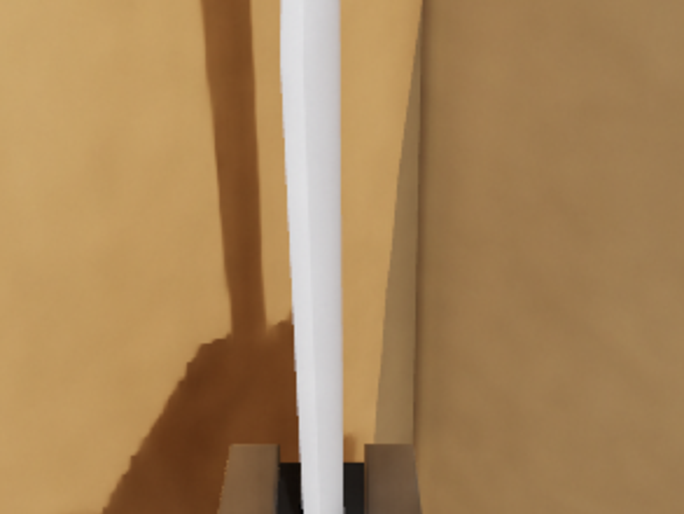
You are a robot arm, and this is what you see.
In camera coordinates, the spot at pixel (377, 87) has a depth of 15.0 cm.
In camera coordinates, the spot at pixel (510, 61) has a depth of 14.8 cm.
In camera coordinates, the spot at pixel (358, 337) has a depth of 17.1 cm.
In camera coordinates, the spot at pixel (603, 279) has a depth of 15.7 cm.
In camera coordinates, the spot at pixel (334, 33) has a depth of 8.2 cm.
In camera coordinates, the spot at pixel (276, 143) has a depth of 13.9 cm.
